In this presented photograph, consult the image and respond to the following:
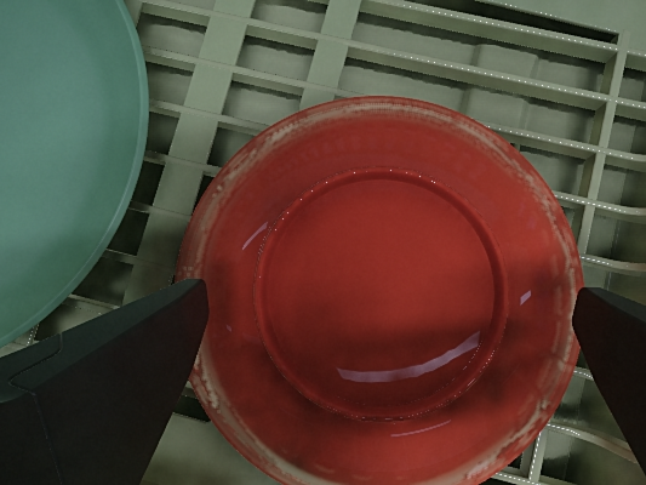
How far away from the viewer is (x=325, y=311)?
0.125 metres

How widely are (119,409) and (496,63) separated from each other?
0.186 metres

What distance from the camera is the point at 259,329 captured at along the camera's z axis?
4.84 inches

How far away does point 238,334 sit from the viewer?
130 millimetres

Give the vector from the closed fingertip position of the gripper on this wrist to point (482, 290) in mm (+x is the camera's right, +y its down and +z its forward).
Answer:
(27, -2, 14)

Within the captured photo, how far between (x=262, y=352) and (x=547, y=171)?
13.9 centimetres

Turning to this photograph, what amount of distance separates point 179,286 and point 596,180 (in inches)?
5.98

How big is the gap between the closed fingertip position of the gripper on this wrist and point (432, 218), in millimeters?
31

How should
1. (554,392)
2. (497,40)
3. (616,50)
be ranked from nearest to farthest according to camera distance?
(554,392), (616,50), (497,40)

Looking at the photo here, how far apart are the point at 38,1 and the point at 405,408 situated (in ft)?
0.665

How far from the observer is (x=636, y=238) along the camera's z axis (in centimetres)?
17.7

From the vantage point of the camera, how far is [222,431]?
164 mm

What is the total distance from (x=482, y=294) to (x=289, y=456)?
72mm

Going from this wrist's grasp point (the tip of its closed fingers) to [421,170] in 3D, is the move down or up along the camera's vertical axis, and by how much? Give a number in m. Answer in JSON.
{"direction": "up", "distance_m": 0.035}

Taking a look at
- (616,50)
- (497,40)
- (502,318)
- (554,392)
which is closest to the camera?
(502,318)

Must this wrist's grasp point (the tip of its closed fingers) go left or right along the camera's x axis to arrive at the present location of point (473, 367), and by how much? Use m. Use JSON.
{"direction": "right", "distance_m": 0.024}

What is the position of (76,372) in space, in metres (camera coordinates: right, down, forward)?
(-0.035, 0.018, 0.067)

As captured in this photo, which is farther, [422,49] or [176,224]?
[422,49]

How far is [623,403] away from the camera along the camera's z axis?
0.086m

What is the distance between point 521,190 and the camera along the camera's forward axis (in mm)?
134

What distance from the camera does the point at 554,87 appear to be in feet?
0.565

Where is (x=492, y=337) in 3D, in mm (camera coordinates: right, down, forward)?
(44, 25, 118)

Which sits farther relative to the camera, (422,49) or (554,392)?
(422,49)

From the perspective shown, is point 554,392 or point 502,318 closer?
point 502,318

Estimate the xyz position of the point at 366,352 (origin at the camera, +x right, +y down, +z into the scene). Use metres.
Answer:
(0.012, 0.029, 0.123)

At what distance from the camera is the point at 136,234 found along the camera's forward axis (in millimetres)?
200

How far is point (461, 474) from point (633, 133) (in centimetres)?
15.6
